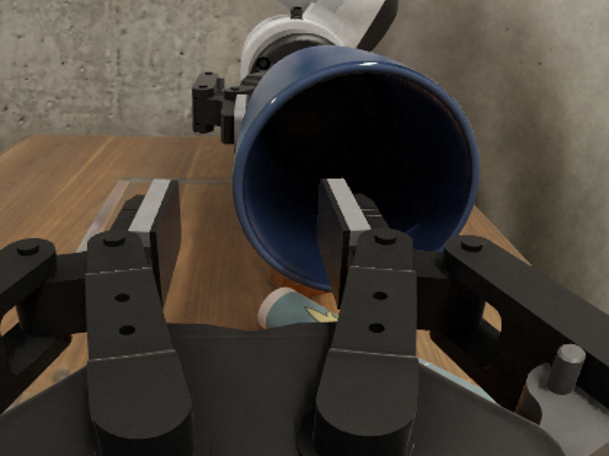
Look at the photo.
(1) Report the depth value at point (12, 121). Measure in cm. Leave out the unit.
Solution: 90.7
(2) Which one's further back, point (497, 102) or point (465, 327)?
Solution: point (497, 102)
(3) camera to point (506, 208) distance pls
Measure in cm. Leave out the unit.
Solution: 108.3
